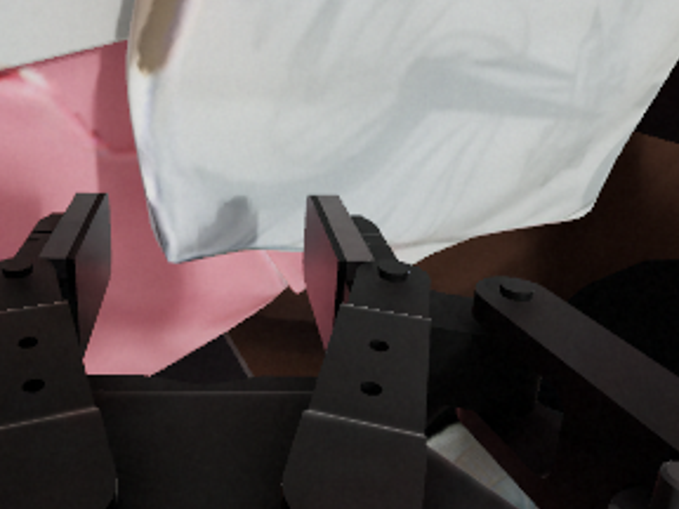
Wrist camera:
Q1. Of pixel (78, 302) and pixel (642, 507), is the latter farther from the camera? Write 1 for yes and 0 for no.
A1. 0

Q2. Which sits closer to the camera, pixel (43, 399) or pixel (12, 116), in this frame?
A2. Should be pixel (43, 399).

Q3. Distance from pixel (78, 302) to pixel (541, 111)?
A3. Just about 6.9 inches.

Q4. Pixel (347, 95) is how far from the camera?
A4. I'd say 7.8 inches.

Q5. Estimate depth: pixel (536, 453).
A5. It's roughly 4.4 inches from the lens.

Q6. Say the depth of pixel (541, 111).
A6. It's roughly 9.3 inches from the lens.

